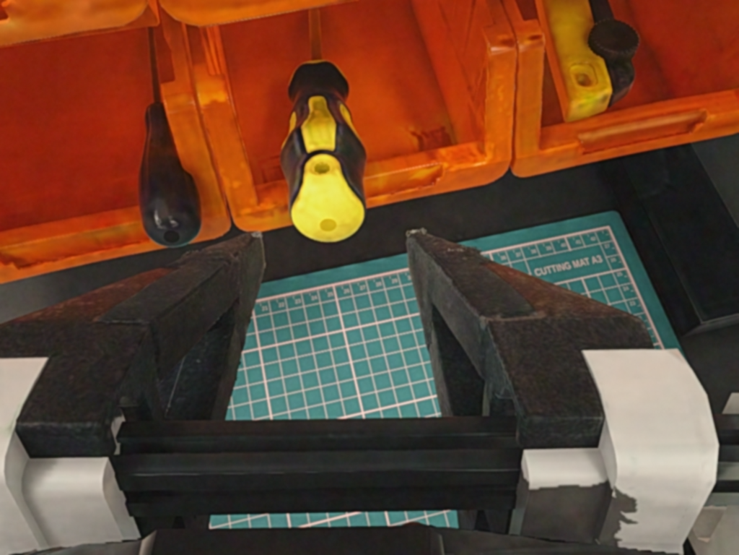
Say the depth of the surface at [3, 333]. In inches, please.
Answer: approx. 4 in
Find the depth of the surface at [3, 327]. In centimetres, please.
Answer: approx. 9 cm
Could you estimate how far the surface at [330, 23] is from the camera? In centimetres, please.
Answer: approx. 30 cm
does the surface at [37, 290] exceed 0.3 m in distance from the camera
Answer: yes
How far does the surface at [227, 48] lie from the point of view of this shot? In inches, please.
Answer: approx. 11 in
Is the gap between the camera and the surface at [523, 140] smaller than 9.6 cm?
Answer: no
